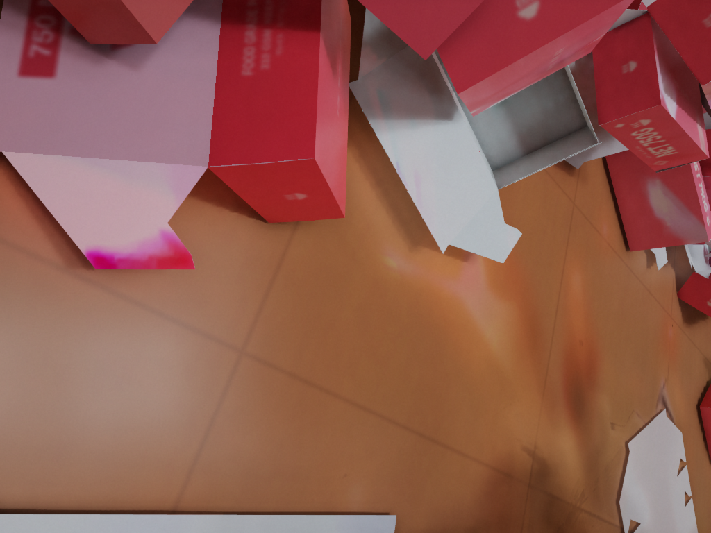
1. Which object lies further away from the lens, pixel (225, 278) or pixel (349, 290)?
A) pixel (225, 278) B) pixel (349, 290)
B) pixel (349, 290)
2. How far does pixel (560, 531) sit from pixel (349, 290)?
A) 4.3 cm B) 43.4 cm C) 9.3 cm D) 20.1 cm
B) 43.4 cm
3. In this picture, how far from the camera is pixel (164, 511)?
A) 41.8 cm B) 29.5 cm C) 59.0 cm
B) 29.5 cm
4. Depth comparison between pixel (560, 531) and pixel (276, 190): which is farther?
A) pixel (276, 190) B) pixel (560, 531)
B) pixel (560, 531)
5. Checking: how far is pixel (55, 431) from my camera right now?
A) 14.4 cm B) 26.4 cm C) 48.5 cm D) 7.8 cm
B) 26.4 cm
6. Find the distance between pixel (151, 100) and the camera.
A) 26.3 cm B) 10.9 cm C) 17.0 cm
A) 26.3 cm
